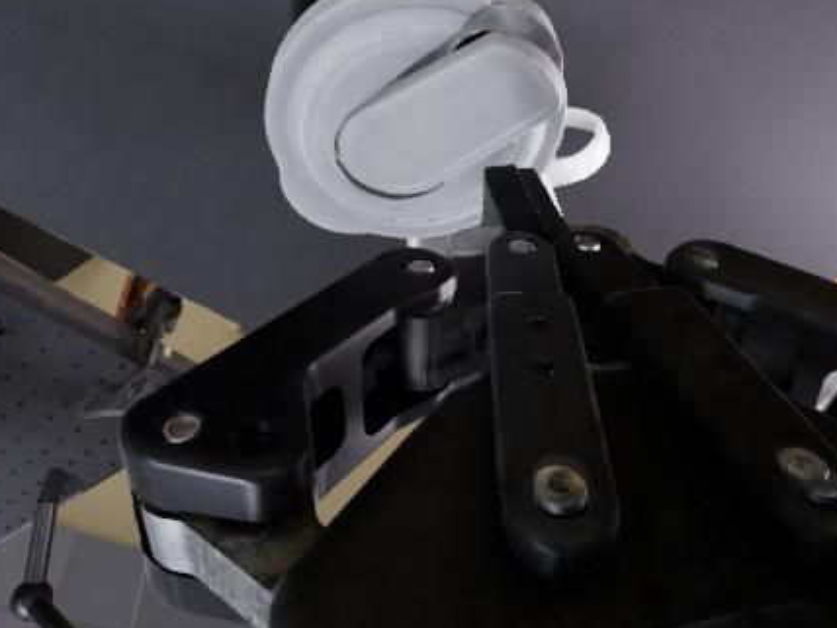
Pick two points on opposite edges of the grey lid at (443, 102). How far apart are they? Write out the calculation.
True size ≈ 8.2 cm
Edge pixels: (266, 102), (567, 102)
Apparent size = 567 − 266 = 301 px
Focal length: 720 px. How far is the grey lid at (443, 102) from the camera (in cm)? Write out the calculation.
Depth = focal length × true size / apparent size = 720 × 8.2 / 301 = 19.6 cm
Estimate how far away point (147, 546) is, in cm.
9.3
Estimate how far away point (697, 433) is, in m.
0.084
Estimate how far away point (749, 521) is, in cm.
7.5
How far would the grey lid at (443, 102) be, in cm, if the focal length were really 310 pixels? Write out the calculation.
Depth = focal length × true size / apparent size = 310 × 8.2 / 301 = 8.4 cm
